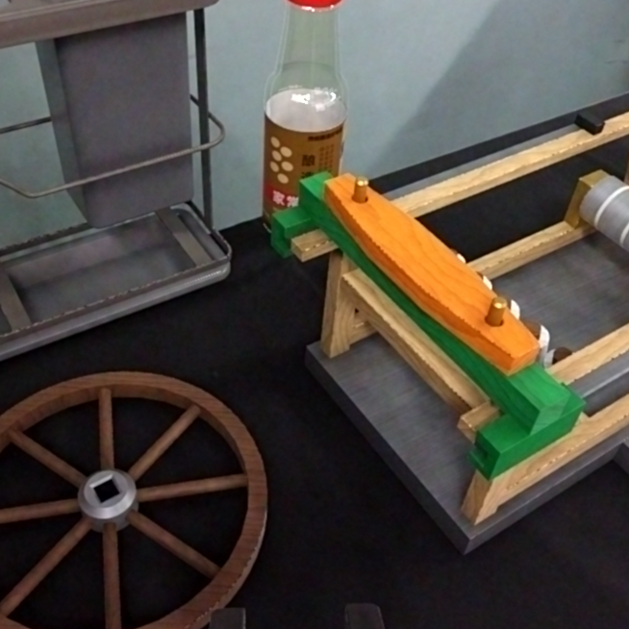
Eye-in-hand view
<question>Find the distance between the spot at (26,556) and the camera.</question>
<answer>0.315m</answer>
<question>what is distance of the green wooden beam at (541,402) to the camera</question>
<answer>0.243m</answer>
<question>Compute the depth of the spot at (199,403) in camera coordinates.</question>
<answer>0.359m</answer>
